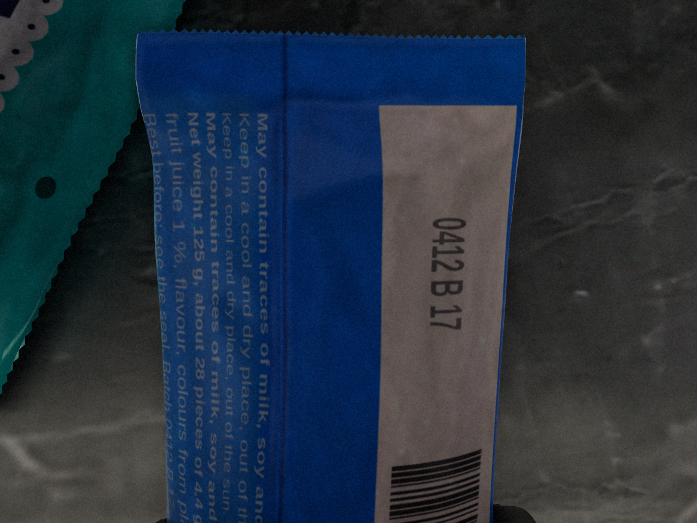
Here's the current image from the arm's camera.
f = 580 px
Comparing the blue snack packet seen at (370, 229) with the surface at (127, 55), the object at greater depth is the surface at (127, 55).
Comparing the surface at (599, 359) with the surface at (157, 60), the object at greater depth is the surface at (599, 359).
Comparing the surface at (156, 413) with the surface at (152, 94), the object at greater depth is the surface at (156, 413).
The image puts the surface at (171, 74) at a depth of 8.3 centimeters.
